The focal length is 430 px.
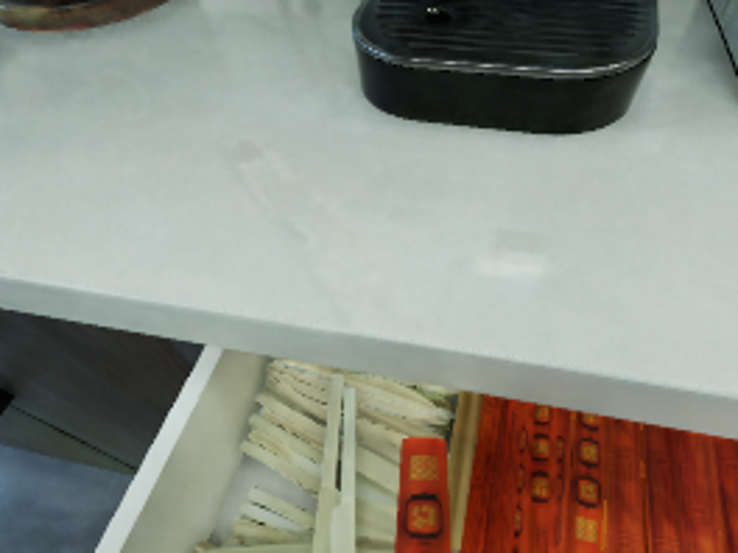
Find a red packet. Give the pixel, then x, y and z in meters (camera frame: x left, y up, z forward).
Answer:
(429, 529), at (-0.025, -0.104, 0.156)

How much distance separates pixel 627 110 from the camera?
0.309m

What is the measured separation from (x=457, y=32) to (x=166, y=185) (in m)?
0.213

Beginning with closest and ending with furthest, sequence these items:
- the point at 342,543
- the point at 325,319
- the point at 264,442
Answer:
the point at 325,319 → the point at 342,543 → the point at 264,442

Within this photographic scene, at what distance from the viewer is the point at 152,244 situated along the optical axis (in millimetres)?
270

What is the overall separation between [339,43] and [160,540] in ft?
1.309

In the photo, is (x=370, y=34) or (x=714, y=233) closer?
(x=714, y=233)

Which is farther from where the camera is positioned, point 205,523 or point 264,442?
point 264,442

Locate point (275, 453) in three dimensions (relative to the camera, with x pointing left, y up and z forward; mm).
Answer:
(69, -137, 310)

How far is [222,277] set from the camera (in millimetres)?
246

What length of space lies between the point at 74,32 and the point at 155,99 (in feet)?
0.538

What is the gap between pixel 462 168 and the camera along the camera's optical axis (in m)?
0.288

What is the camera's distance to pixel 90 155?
0.339m

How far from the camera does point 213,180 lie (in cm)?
30.6

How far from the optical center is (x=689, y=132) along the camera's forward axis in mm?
290

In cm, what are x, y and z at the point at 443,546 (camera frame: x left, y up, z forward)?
(-2.9, -10.7, 15.0)

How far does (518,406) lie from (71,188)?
13.03 inches

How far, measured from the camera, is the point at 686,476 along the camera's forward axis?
0.239 metres
